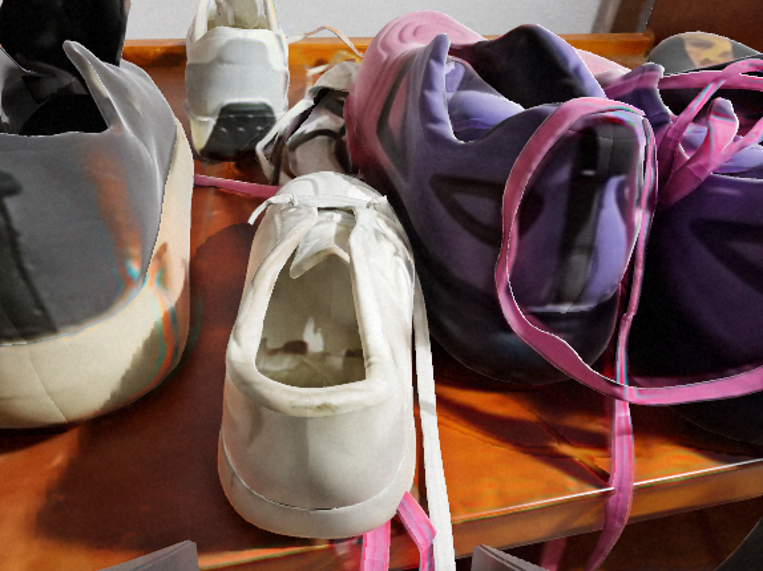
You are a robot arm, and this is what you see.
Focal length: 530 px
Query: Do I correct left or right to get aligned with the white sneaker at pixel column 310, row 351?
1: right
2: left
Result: 2
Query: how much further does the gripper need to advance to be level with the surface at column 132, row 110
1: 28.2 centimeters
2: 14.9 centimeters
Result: 2
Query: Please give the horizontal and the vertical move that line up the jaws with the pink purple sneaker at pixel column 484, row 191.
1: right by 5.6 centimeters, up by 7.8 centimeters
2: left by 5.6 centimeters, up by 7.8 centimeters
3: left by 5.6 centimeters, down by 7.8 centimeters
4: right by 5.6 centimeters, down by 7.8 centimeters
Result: 1
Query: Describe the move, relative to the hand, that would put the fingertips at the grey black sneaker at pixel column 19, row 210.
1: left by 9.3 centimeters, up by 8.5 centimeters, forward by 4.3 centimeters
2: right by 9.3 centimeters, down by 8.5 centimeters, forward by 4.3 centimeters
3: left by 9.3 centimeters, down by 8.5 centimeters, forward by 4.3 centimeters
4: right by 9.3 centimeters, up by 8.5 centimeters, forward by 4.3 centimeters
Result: 1
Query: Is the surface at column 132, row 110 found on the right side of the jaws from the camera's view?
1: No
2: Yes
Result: 1
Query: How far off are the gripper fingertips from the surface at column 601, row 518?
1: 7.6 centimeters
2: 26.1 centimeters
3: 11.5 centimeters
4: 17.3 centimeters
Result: 3
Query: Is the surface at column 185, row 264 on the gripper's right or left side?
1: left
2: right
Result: 1
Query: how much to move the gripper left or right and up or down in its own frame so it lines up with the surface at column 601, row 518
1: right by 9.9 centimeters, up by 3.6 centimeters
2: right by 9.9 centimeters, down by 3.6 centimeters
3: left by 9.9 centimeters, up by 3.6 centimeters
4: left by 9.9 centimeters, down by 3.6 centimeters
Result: 2
